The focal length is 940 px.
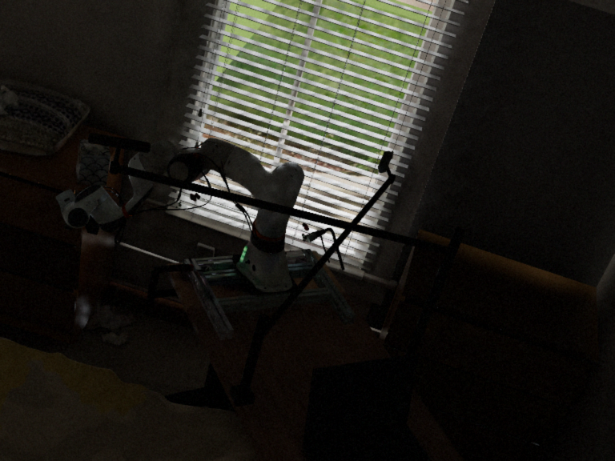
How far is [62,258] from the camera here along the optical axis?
3756 mm

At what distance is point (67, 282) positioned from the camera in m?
3.818

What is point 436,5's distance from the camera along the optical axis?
3319mm

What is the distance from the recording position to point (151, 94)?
3865 mm

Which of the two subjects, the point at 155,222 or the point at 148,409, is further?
the point at 155,222

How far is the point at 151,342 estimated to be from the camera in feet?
13.565

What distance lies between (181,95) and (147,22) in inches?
12.41

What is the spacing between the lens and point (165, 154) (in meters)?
3.199

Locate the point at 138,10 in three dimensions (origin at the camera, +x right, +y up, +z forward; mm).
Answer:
(-659, 860, 3677)

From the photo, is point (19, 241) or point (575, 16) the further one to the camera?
point (19, 241)

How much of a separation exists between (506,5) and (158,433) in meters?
1.891

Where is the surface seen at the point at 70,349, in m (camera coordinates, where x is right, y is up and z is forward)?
(-1.005, -0.505, 3.992)

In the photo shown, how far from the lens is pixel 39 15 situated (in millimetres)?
3801

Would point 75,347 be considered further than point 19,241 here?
Yes

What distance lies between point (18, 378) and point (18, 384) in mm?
21

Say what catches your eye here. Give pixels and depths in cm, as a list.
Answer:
- patterned tissue box [86, 174]: 358.1 cm
- blind slat [344, 135]: 368.4 cm

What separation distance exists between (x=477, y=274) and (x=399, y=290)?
334 mm

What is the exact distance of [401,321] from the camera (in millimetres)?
3599
